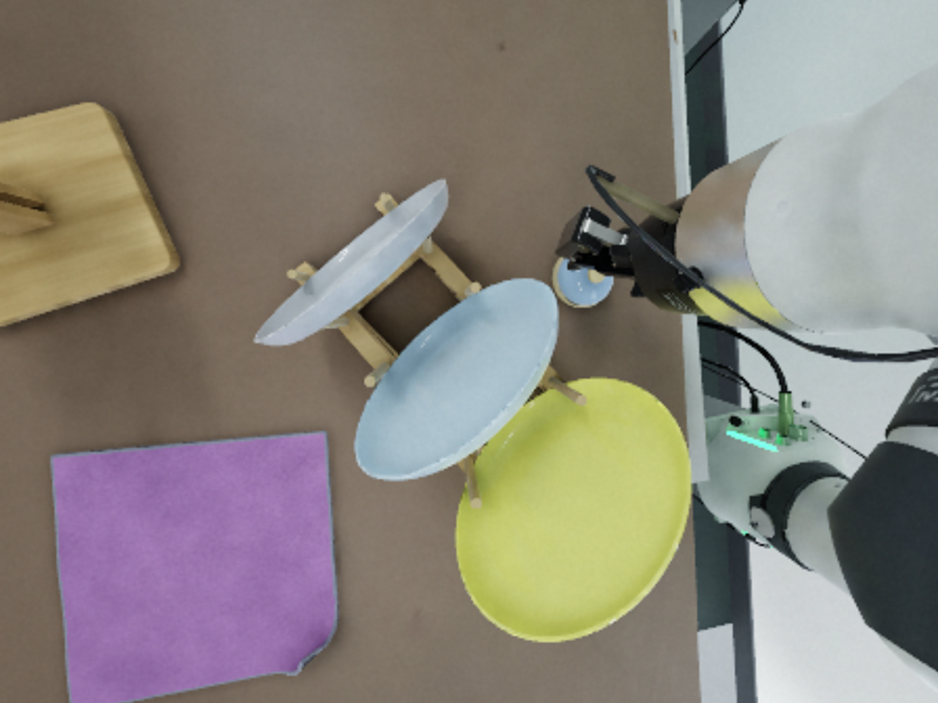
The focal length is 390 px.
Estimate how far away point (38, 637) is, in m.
0.359
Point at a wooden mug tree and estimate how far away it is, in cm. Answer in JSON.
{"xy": [80, 180], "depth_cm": 34.2}
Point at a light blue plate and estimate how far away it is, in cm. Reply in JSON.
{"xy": [434, 383], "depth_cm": 31.4}
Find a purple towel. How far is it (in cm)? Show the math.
Pixel: (172, 547)
Edge pixels: (187, 441), (208, 686)
Size in the image = √((208 − 187)² + (686 − 441)²) = 246 px
Real size ≈ 24.3 cm
Depth = focal length × real size ÷ size in the image = 390 × 24.3 ÷ 246 = 38.5 cm
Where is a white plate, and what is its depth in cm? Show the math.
Pixel: (407, 233)
Edge pixels: (267, 345), (447, 195)
Size in the image = √((447 − 267)² + (345 − 195)²) = 234 px
Real size ≈ 15.3 cm
Depth = focal length × real size ÷ size in the image = 390 × 15.3 ÷ 234 = 25.5 cm
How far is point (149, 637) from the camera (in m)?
0.371
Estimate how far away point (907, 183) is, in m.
0.100
